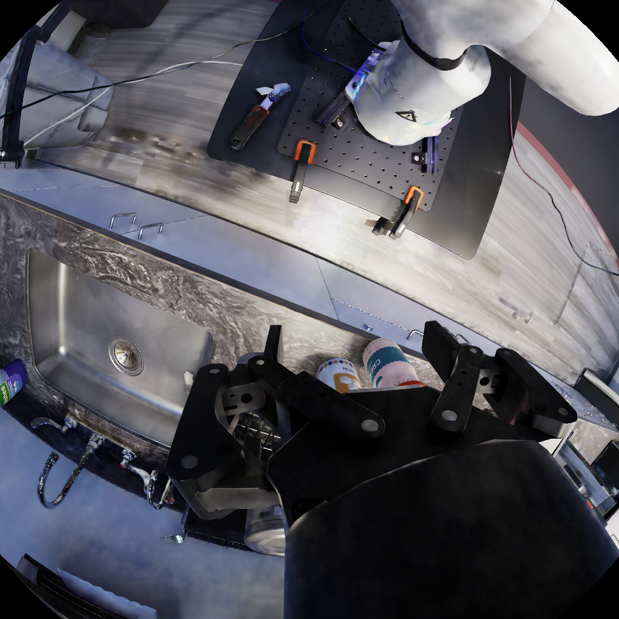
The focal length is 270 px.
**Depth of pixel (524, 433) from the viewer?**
That's 69 mm.

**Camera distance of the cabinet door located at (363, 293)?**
The depth is 877 mm.

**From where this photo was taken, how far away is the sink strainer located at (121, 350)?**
Close to 639 mm.

